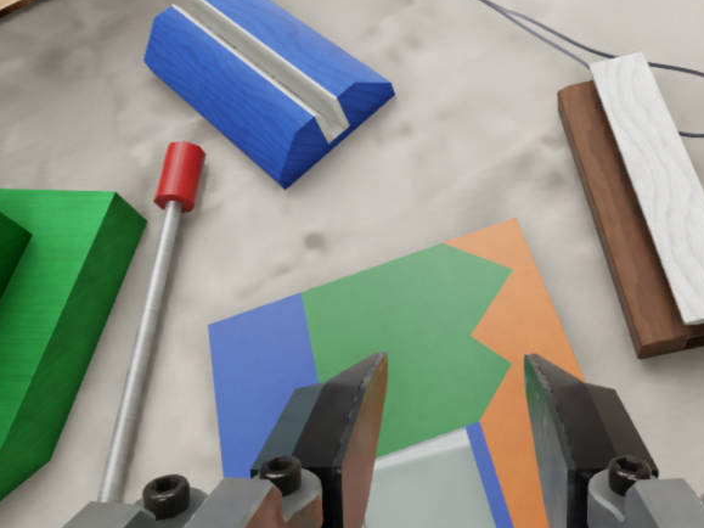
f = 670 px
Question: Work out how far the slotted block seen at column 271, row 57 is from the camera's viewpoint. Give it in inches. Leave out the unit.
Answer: 11.5

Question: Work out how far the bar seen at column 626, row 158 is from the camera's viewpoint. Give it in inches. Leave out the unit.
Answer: 8.5

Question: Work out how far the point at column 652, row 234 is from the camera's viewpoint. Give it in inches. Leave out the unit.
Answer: 8.0

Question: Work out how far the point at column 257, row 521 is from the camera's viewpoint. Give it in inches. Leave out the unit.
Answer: 3.0

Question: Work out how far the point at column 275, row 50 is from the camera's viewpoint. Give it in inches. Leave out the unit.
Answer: 11.5

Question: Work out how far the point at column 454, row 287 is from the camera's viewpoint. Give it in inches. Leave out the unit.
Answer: 9.4

